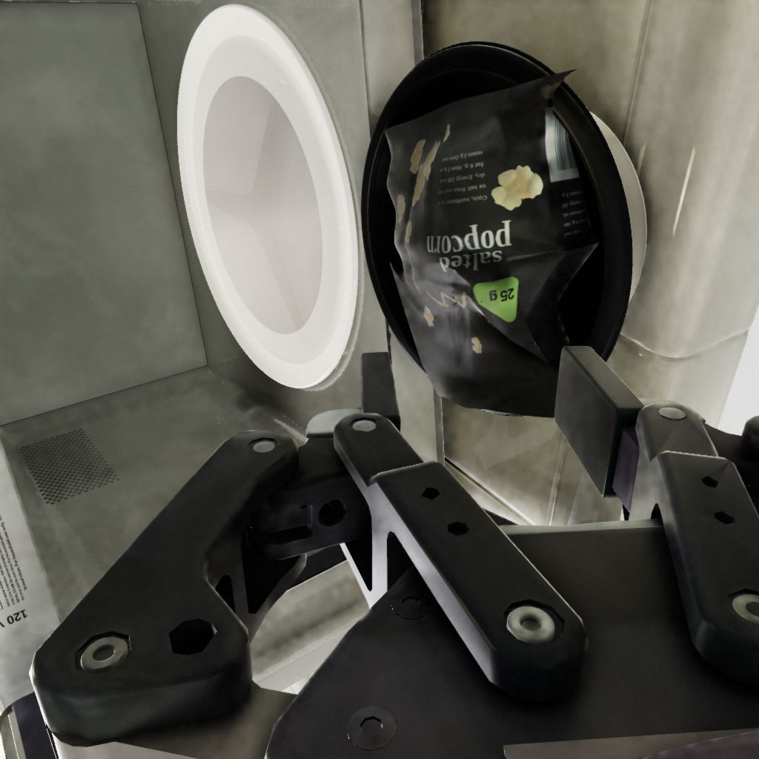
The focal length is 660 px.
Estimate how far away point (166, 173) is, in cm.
63.4
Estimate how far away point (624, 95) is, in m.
0.295
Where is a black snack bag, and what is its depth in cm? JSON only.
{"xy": [479, 285], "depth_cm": 27.4}
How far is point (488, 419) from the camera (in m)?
0.437
